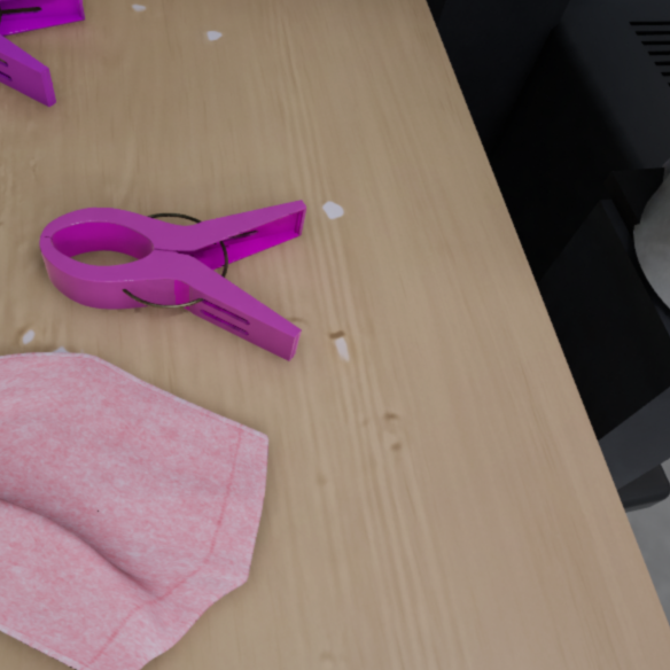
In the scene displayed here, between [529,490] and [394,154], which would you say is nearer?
[529,490]

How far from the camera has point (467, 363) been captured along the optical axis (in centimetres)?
41.7

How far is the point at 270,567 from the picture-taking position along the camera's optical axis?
1.118ft

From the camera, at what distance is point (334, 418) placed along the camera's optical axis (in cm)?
38.5

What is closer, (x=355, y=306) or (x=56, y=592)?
(x=56, y=592)

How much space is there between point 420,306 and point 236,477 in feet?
0.512

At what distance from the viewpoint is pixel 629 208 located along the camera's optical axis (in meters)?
0.493

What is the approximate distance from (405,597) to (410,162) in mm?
289

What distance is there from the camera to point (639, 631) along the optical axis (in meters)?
0.355

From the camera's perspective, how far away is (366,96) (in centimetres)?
51.7

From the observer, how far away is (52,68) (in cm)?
47.9

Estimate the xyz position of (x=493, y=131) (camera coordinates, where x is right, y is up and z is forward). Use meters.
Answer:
(0.199, 0.255, 0.885)

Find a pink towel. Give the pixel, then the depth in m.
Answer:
[77, 539], 0.311 m

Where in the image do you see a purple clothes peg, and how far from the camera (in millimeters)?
[170,271], 381 millimeters

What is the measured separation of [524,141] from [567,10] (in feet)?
0.471

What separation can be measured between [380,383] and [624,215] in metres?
0.232

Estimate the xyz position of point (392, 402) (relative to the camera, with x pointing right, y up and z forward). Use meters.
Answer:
(0.033, -0.038, 0.396)

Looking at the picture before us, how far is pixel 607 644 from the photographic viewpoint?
349 millimetres
